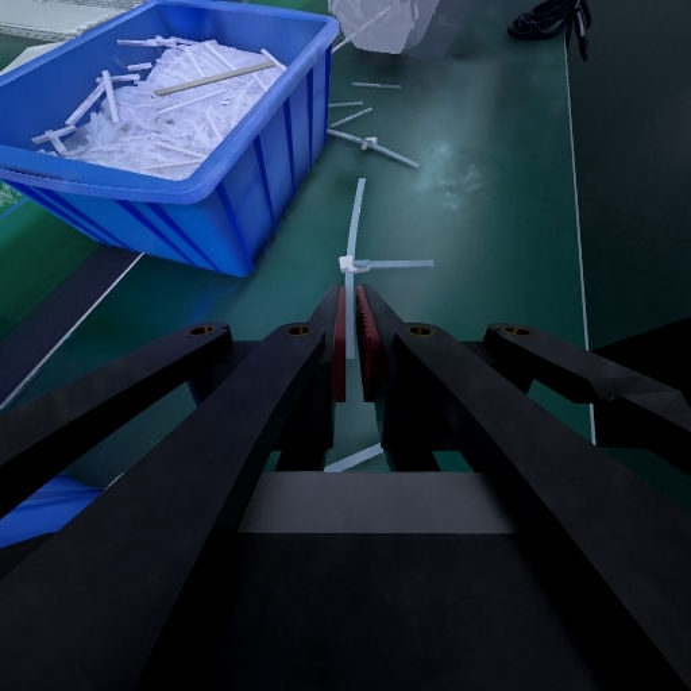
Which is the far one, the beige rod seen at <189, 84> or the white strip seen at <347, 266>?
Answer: The beige rod
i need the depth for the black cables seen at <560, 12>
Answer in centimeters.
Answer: Approximately 36.1 cm
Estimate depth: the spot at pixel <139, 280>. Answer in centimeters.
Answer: Approximately 17.9 cm
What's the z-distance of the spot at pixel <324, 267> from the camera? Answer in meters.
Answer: Approximately 0.184 m
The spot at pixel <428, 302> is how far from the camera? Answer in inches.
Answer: Approximately 6.7 in
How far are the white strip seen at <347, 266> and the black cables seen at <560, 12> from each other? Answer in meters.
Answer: Approximately 0.651 m
